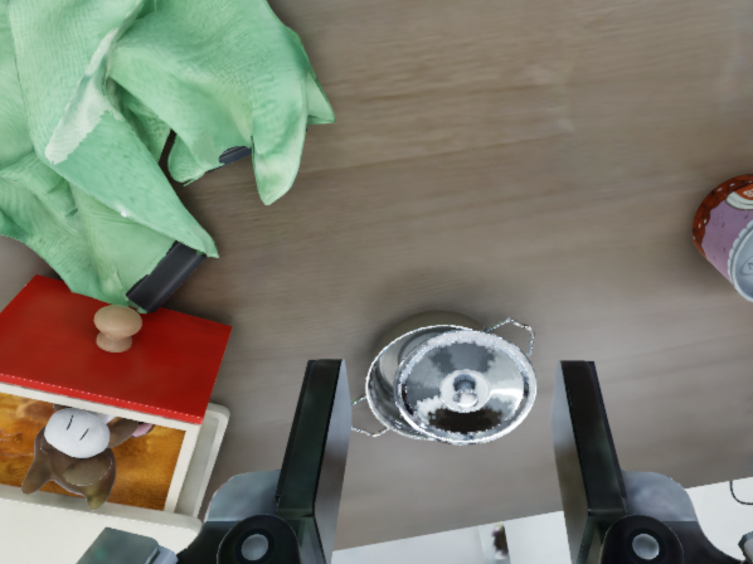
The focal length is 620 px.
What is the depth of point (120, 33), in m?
0.29
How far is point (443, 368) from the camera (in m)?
0.41
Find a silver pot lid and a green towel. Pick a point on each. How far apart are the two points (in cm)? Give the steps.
Silver pot lid: pixel (441, 374), depth ≈ 41.4 cm
Green towel: pixel (56, 116), depth ≈ 27.7 cm
Offset in the image plane ≈ 21.6 cm
Depth offset = 41.4 - 27.7 = 13.7 cm
Total distance = √(offset in the image plane² + depth offset²) = √(21.6² + 13.7²) = 25.6 cm
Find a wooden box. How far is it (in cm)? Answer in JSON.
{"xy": [68, 353], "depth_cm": 32.3}
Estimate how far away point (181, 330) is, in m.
0.38
